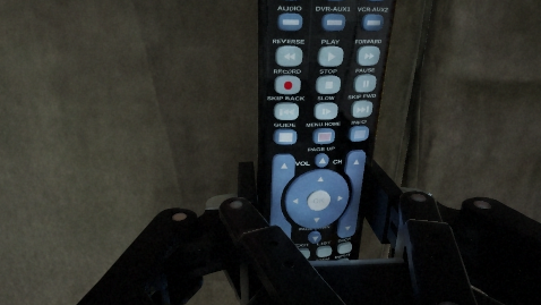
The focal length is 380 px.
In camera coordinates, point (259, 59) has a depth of 5 inches.
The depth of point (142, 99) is 7 inches.
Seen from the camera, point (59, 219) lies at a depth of 8 inches.
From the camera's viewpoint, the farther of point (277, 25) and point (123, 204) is point (123, 204).
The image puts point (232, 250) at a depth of 5 inches.
